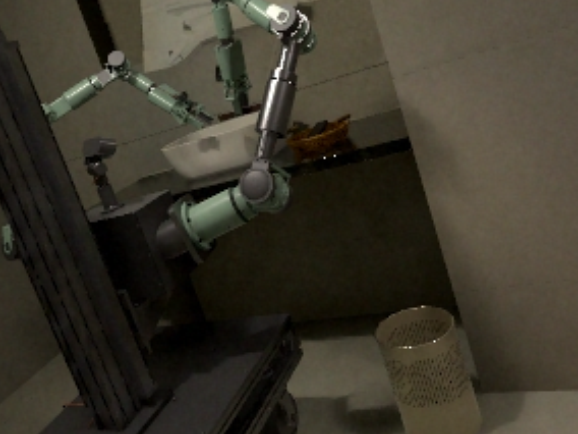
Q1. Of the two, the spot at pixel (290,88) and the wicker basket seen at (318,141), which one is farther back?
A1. The wicker basket seen at (318,141).

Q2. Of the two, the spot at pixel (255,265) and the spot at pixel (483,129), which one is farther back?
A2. The spot at pixel (255,265).

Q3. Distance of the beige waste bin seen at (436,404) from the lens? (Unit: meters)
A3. 1.56 m.

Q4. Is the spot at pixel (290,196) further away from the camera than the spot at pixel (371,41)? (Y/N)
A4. N.

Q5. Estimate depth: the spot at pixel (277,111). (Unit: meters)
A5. 1.35 m.

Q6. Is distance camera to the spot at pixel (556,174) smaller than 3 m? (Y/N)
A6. Y.

